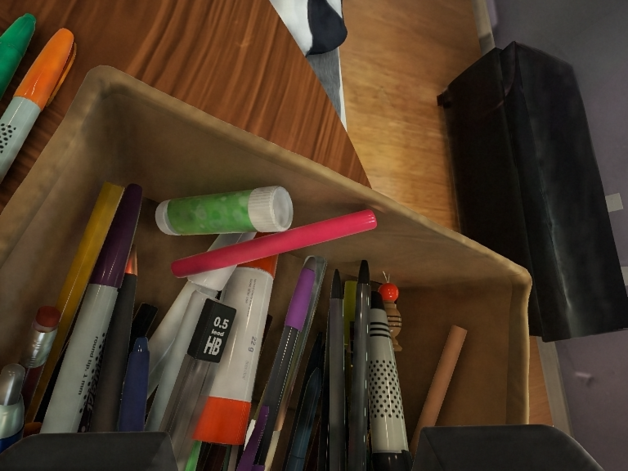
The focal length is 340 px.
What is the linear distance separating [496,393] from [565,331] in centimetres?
129.7

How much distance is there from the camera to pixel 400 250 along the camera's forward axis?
0.184 metres

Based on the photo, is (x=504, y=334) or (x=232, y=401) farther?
(x=504, y=334)

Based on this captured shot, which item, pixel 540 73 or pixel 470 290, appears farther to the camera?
pixel 540 73

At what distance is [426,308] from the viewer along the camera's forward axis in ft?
0.722

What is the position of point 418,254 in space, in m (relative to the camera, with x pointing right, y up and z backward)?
(0.056, -0.010, -0.183)

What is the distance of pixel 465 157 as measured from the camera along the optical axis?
1.586 metres

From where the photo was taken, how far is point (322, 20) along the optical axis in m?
0.876

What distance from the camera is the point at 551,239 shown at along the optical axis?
4.012 ft

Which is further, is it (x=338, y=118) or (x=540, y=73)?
(x=540, y=73)

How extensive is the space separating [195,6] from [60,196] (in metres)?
0.199

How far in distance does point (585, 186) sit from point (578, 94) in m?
0.444

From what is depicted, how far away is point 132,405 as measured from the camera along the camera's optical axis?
0.424 ft

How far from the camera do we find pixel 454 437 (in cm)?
4.3

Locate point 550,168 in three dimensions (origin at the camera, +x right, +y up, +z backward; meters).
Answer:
(0.904, 0.258, -1.303)

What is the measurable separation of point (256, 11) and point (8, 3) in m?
0.150

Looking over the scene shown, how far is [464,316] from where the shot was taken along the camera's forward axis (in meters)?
0.192
